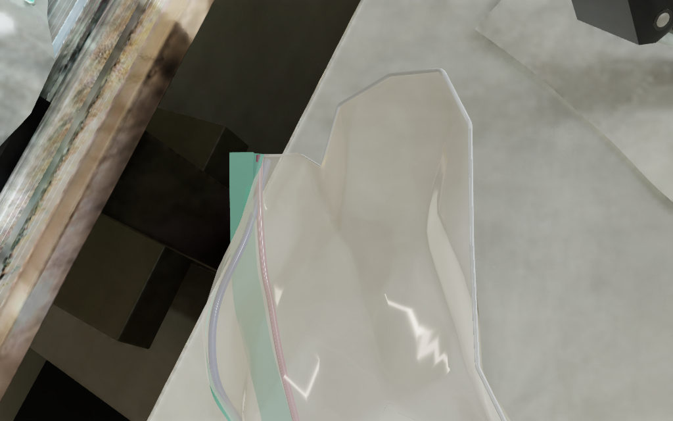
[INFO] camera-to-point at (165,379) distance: 52.2 inches.
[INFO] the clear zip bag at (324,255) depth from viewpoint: 6.7 inches.
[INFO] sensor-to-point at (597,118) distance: 8.8 inches.
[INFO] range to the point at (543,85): 9.4 inches.
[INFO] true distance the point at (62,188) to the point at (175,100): 46.2 inches.
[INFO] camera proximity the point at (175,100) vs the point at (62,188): The point at (62,188).
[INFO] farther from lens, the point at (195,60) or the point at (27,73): The point at (195,60).
